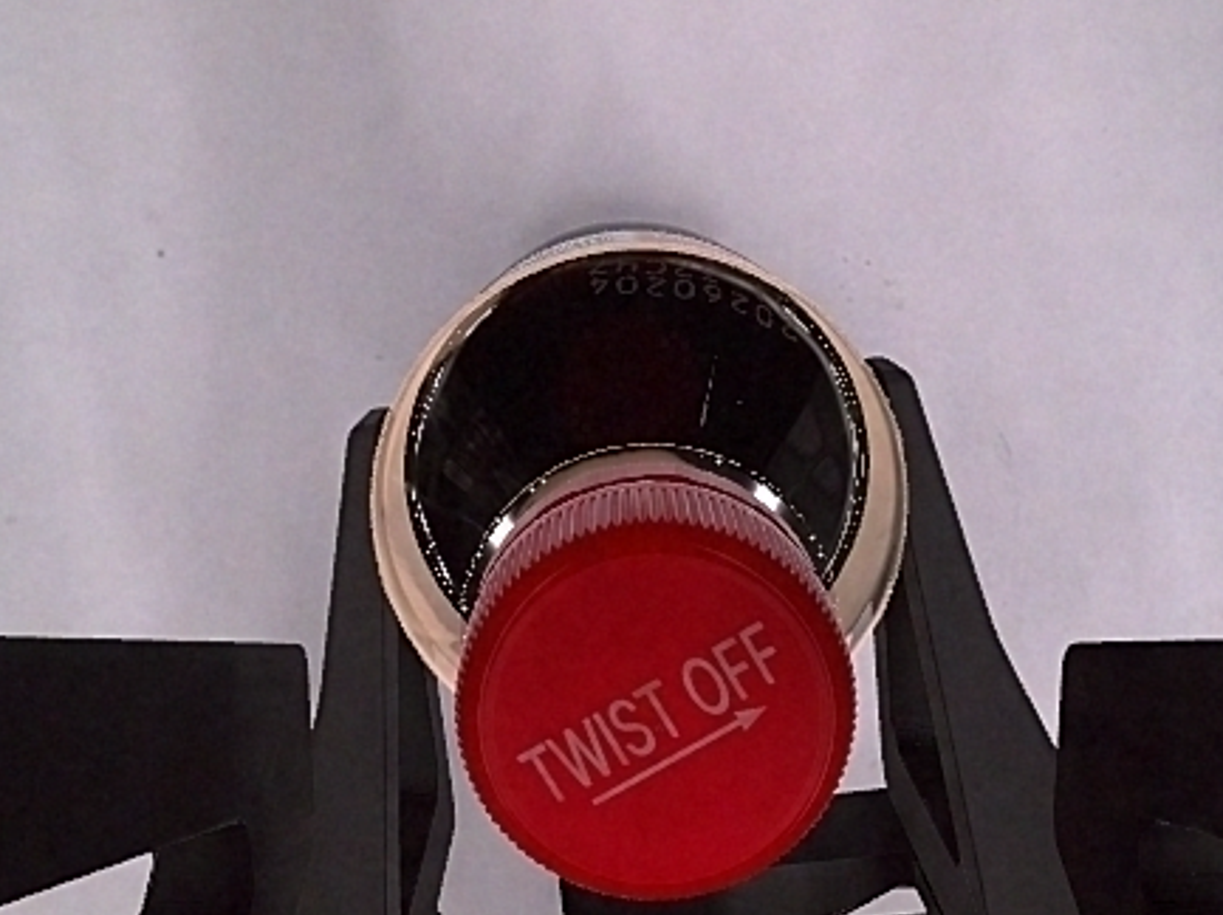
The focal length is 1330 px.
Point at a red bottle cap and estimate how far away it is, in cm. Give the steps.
Location: (634, 631)
Opposite edges: (585, 494), (716, 889)
Apparent size = √((716 - 585)² + (889 - 494)²) = 416 px
Actual size ≈ 3.0 cm
Distance = focal length · actual size / apparent size = 1330 · 3.0 / 416 = 9.6 cm
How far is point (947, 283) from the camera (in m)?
0.253
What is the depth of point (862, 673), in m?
0.265
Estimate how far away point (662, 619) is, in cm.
9.4
